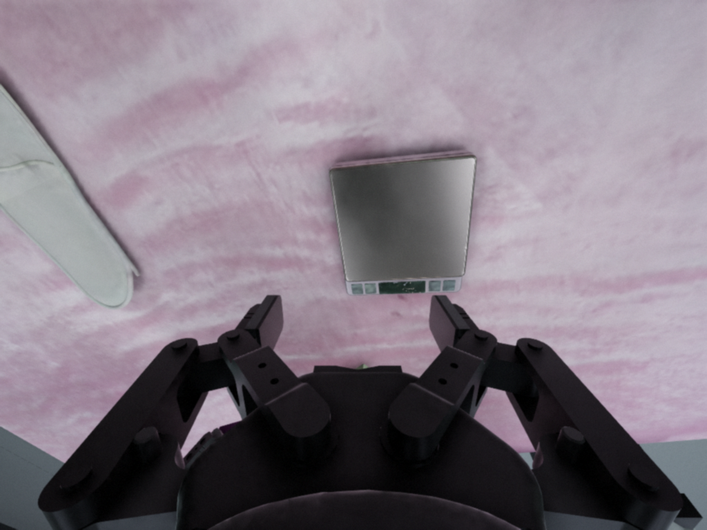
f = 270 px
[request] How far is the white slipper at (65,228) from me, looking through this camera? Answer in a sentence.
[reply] The distance between the lens and the white slipper at (65,228) is 24.6 cm.
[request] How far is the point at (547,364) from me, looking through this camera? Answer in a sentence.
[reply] The distance between the lens and the point at (547,364) is 9.5 cm.
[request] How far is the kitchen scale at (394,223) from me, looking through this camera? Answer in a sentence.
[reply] The distance between the lens and the kitchen scale at (394,223) is 20.2 cm.
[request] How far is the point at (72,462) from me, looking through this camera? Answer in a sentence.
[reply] The distance between the lens and the point at (72,462) is 6.3 cm.
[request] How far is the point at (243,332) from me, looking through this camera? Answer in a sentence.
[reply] The distance between the lens and the point at (243,332) is 11.4 cm.
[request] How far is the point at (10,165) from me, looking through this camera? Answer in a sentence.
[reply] The distance between the lens and the point at (10,165) is 21.6 cm.
